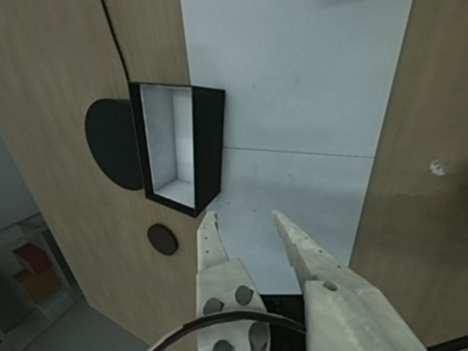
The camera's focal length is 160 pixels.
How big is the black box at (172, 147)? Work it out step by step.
Physical size ≈ 15.1 cm
Opposite edges: (170, 208), (176, 84)
Size in pixels = √((176 - 170)² + (208 - 84)²) = 124 px
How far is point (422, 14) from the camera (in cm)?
12.2
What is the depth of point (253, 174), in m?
0.21
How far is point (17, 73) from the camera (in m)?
0.35
